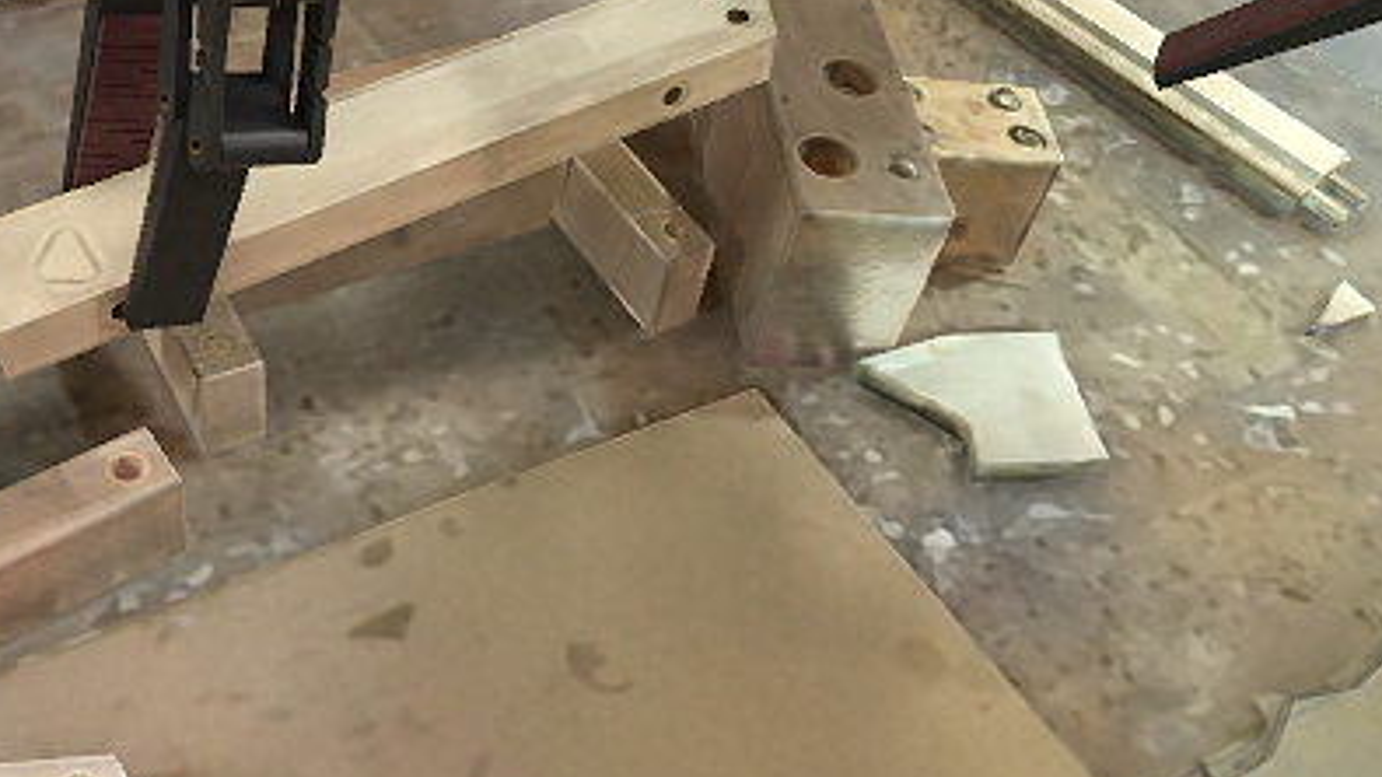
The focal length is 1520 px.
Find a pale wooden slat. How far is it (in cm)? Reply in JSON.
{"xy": [526, 96], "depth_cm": 48.7}
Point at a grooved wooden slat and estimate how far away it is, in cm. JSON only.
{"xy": [1303, 166], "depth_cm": 69.0}
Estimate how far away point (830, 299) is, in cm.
55.4
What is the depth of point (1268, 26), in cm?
44.7
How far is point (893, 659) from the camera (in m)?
0.496
